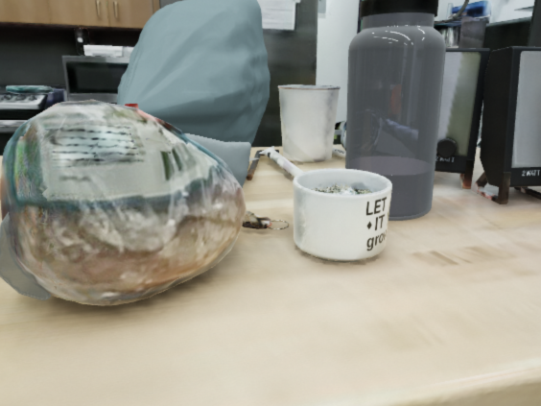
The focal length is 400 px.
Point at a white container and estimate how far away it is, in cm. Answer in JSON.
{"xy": [338, 199], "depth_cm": 28.7}
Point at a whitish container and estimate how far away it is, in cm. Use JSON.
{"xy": [301, 132], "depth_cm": 60.5}
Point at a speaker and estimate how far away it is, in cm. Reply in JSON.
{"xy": [514, 101], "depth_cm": 42.4}
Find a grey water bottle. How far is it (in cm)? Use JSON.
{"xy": [402, 95], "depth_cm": 35.5}
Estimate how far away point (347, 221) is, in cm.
29.2
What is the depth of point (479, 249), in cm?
33.6
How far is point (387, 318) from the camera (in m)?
0.242
